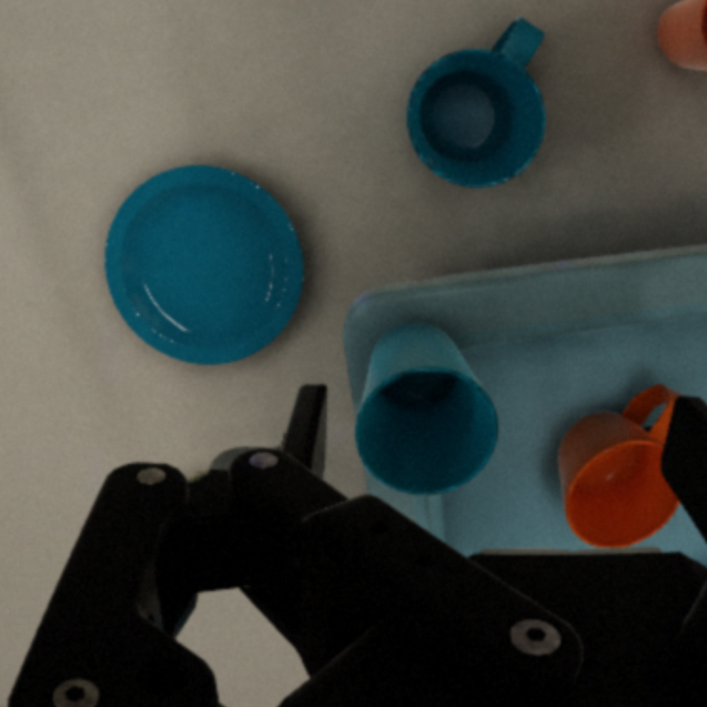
**Question:** Could you estimate how much farther the blue saucer at [185, 282] is from the camera than the blue cup at [415, 445]?
A. 10 cm
B. 4 cm
C. 6 cm
**Answer:** A. 10 cm

**Question:** Could you estimate how much farther the spot at [103, 181] is from the camera than the spot at [113, 527]?
A. 21 cm
B. 39 cm
**Answer:** A. 21 cm

**Question:** Could you estimate how much farther the spot at [308, 143] is from the camera than the spot at [344, 588]?
A. 21 cm
B. 7 cm
C. 4 cm
D. 12 cm
**Answer:** A. 21 cm

